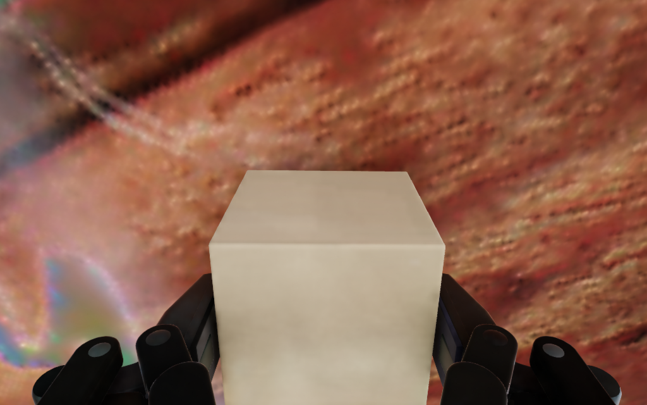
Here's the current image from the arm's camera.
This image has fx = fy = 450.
the beige block at (288, 269) → the spot at pixel (167, 342) length:
33 mm
the spot at pixel (404, 293) depth (from camera):
117 mm
the beige block at (288, 269) depth:
114 mm
depth to the spot at pixel (129, 254):
211 mm
